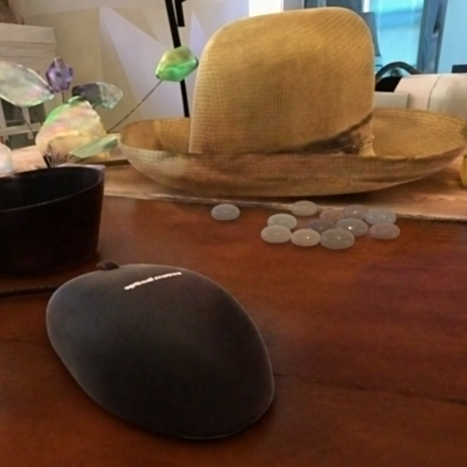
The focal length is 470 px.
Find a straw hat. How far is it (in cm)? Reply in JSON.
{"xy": [264, 72], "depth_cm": 38.3}
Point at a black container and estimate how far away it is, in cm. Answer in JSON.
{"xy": [49, 218], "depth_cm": 23.8}
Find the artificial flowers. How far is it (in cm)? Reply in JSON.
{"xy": [74, 122], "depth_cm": 55.8}
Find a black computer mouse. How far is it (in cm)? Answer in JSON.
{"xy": [204, 351], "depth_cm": 13.6}
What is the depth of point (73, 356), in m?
0.15
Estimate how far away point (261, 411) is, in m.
0.14
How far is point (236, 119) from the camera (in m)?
0.40
